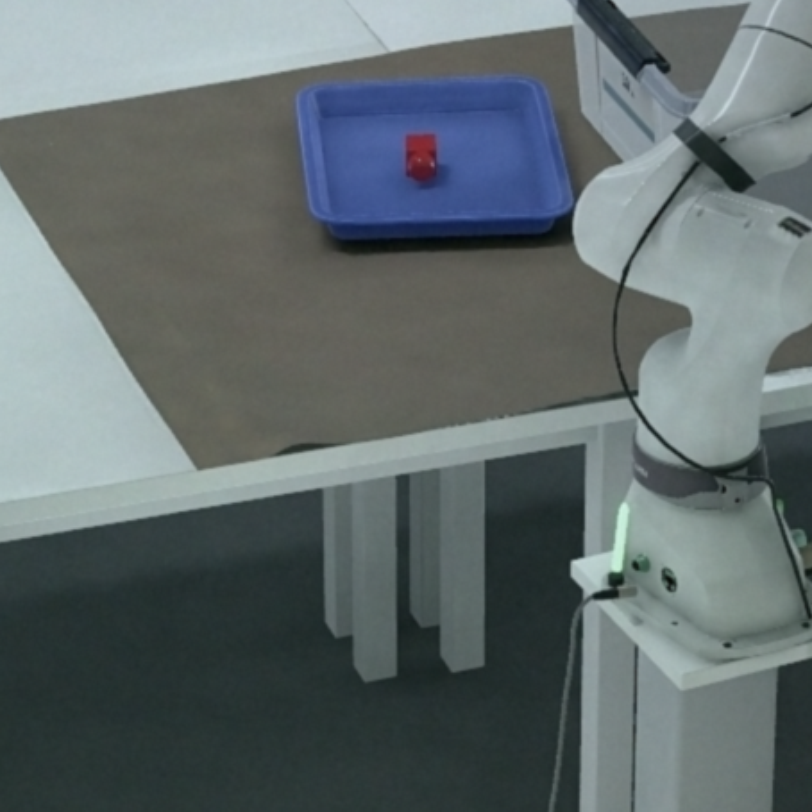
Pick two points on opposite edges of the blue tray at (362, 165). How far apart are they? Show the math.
Real size ≈ 26.5 cm
Opposite edges: (304, 163), (561, 153)
Apparent size = √((561 - 304)² + (163 - 153)²) = 257 px
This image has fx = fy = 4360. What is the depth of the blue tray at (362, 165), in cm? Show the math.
Depth = focal length × real size / apparent size = 4360 × 26.5 / 257 = 449.6 cm
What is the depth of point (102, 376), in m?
4.139
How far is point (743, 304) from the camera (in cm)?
380.1
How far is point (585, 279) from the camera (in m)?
4.293
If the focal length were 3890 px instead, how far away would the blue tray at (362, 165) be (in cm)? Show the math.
Depth = focal length × real size / apparent size = 3890 × 26.5 / 257 = 401.1 cm
